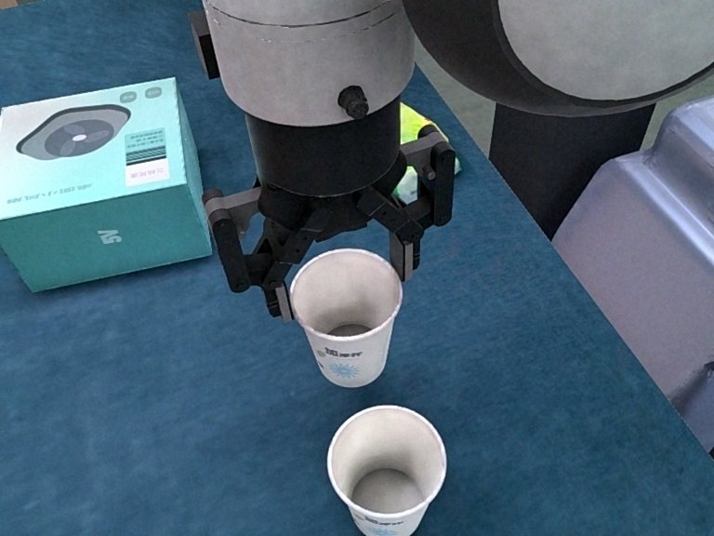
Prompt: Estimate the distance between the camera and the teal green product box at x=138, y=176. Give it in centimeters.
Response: The teal green product box at x=138, y=176 sits 56.7 cm from the camera.

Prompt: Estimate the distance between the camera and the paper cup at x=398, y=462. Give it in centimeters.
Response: The paper cup at x=398, y=462 sits 47.5 cm from the camera.

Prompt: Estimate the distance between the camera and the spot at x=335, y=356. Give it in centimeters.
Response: The spot at x=335, y=356 sits 43.4 cm from the camera.

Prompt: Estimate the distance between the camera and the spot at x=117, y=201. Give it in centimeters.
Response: The spot at x=117, y=201 sits 55.7 cm from the camera.

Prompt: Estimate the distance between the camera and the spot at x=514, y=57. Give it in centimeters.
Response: The spot at x=514, y=57 sits 15.8 cm from the camera.

